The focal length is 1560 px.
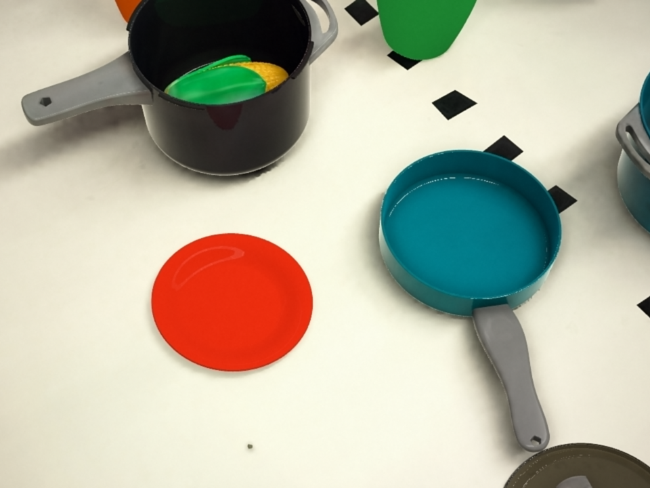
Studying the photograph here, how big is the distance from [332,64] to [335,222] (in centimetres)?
13.2

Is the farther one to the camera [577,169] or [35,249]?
[577,169]

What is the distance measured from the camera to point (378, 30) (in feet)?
3.572

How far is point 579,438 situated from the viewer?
922mm

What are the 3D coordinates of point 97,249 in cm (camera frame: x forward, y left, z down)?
(97.1, 14.2, 0.3)

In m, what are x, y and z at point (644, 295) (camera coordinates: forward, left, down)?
(0.982, -0.201, 0.032)

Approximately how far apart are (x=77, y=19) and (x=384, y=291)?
298 millimetres

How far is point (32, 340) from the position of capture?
932 millimetres

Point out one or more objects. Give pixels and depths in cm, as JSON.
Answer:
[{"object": "red plate", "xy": [238, 316], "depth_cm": 94.9}, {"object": "small teal frying pan", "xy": [446, 216], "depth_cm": 100.1}]

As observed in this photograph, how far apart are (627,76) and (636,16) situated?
0.057m

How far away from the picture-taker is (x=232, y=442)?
904 millimetres

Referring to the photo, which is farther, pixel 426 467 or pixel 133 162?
pixel 133 162

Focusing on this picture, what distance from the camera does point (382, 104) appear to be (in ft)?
3.453

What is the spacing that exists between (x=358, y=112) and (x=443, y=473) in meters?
0.268

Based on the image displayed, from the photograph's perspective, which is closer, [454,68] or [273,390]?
[273,390]

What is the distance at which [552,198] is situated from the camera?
101.8 cm

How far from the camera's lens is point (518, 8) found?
1110 mm

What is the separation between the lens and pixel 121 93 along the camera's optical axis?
947 mm
